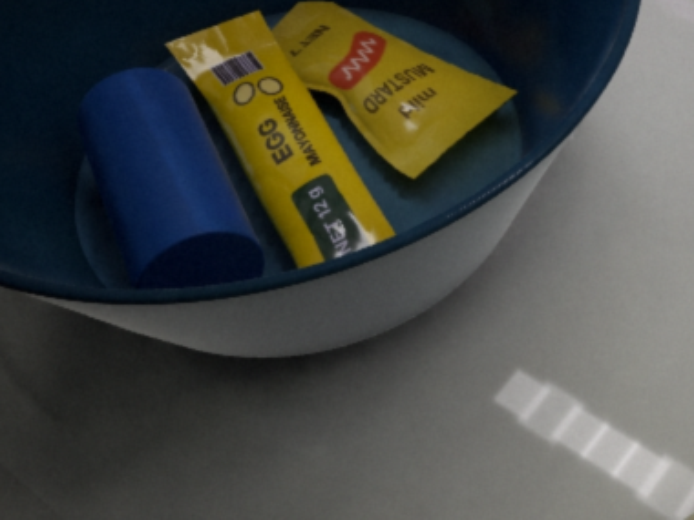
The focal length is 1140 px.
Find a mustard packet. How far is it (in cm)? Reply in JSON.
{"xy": [439, 108], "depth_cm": 29.9}
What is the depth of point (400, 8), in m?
0.329
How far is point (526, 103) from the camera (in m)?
0.296
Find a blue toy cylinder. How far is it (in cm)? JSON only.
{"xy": [148, 128], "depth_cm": 26.9}
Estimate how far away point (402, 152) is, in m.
0.291
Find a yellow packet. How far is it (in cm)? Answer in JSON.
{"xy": [258, 75], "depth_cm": 31.0}
